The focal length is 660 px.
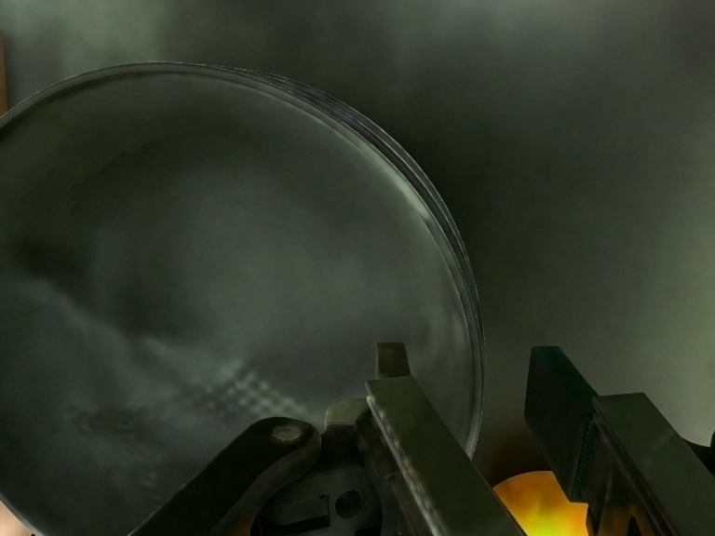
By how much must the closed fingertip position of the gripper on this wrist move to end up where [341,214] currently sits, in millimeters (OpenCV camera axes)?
(-33, -47, 49)

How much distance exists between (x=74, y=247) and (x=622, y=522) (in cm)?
19.6

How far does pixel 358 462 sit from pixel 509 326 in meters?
0.15

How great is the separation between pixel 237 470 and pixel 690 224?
0.640 feet

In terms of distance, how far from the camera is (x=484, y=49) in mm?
237

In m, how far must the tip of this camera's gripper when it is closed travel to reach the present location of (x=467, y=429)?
0.01

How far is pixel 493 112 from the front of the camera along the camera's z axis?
24.2cm

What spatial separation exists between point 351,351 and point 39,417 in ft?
0.36

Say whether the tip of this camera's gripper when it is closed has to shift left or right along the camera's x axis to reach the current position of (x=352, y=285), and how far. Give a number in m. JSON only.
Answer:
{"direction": "left", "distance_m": 0.030}

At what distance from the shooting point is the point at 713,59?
221mm

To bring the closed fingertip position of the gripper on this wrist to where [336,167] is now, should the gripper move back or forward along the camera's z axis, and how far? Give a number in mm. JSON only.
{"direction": "forward", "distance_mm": 35}

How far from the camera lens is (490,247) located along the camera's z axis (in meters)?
0.25

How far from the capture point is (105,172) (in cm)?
22.0

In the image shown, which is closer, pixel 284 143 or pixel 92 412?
pixel 284 143

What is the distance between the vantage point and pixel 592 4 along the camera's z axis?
0.740 feet

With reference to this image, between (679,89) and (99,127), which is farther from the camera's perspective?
(679,89)

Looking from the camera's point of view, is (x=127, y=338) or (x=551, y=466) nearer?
(x=551, y=466)

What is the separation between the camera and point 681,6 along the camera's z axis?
0.22 meters

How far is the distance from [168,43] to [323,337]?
0.436 ft

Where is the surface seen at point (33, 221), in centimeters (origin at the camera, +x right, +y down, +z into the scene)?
(-10.7, -1.5, 21.8)

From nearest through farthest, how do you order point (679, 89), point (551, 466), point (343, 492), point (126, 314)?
1. point (343, 492)
2. point (551, 466)
3. point (679, 89)
4. point (126, 314)

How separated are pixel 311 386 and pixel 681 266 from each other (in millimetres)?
141

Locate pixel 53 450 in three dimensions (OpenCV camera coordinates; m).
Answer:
(-0.106, 0.064, 0.230)

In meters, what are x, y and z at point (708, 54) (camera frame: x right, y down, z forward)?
(0.117, -0.071, 0.221)

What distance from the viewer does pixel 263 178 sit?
0.734 ft

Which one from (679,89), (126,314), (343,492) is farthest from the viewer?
(126,314)

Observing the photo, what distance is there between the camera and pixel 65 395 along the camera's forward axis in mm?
239
